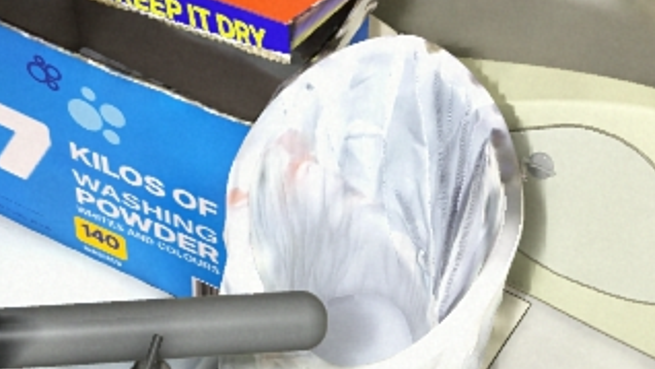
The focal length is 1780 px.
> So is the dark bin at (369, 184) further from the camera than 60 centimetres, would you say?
Yes
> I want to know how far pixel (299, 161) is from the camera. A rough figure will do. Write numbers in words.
One hundred twenty-one centimetres
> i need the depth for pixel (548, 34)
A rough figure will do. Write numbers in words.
One hundred eighty-one centimetres
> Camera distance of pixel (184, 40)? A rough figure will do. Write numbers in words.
One hundred forty-three centimetres
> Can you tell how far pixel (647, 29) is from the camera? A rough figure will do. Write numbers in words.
One hundred seventy-five centimetres
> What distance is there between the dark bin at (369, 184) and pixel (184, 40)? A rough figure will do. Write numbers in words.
Twenty-three centimetres
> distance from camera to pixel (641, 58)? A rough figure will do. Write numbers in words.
One hundred seventy-eight centimetres
